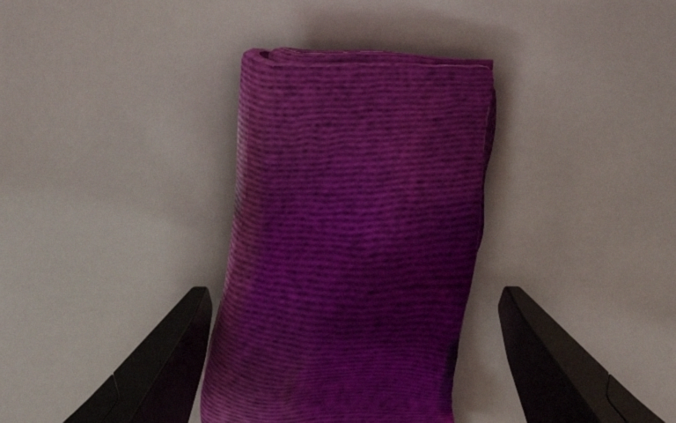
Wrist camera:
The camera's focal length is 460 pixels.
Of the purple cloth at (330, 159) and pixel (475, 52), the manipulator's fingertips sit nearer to the purple cloth at (330, 159).
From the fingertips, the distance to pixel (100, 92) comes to 99 millimeters.
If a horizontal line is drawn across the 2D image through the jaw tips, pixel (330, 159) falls above it.
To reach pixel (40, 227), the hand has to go left.
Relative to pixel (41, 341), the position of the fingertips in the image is higher.
